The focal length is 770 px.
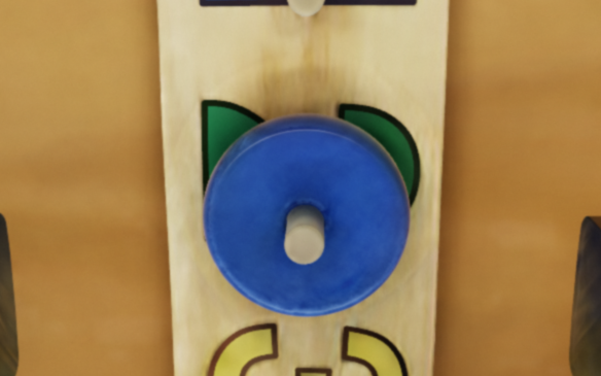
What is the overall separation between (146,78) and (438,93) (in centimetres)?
5.8

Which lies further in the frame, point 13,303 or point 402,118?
point 402,118

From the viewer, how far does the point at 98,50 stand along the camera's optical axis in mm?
153

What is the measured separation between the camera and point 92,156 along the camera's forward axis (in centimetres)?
15.9

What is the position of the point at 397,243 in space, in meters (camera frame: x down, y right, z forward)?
(0.010, 0.018, 0.140)

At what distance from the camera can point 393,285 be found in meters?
0.154

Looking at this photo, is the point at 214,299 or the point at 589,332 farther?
the point at 214,299

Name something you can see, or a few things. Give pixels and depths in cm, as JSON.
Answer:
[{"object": "blue round block", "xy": [292, 150], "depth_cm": 13.5}]

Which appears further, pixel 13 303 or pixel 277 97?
pixel 277 97

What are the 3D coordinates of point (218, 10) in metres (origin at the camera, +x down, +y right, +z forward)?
(-0.032, -0.015, 0.140)

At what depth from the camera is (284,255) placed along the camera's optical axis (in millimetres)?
140

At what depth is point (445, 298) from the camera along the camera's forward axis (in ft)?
0.547

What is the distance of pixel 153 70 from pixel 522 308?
93 mm

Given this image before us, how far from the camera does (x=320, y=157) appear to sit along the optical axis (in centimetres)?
13.6

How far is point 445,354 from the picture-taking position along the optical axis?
0.170 m

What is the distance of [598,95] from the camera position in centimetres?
15.5

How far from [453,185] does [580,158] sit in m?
0.027
